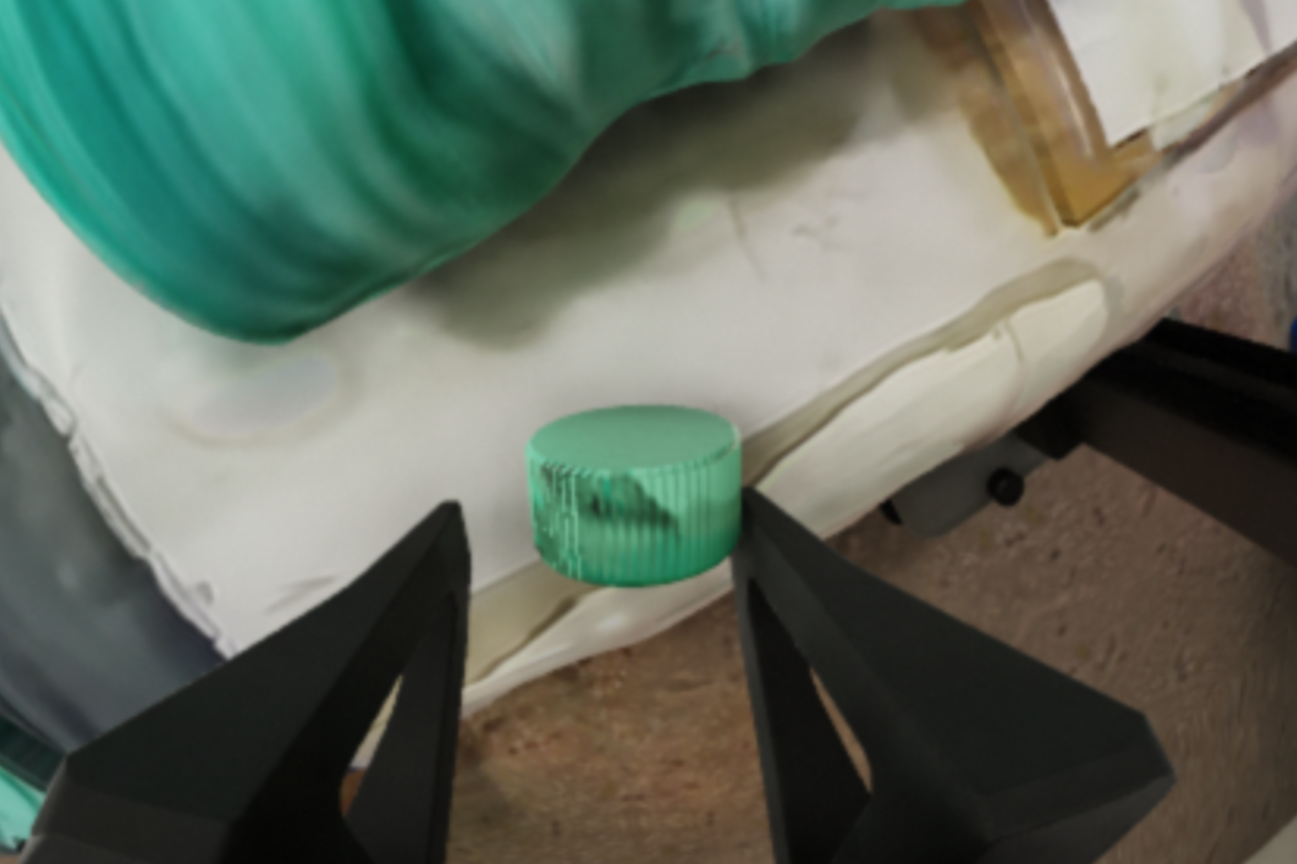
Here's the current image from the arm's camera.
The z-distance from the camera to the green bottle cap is 0.089 m.
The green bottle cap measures 0.029 m across.
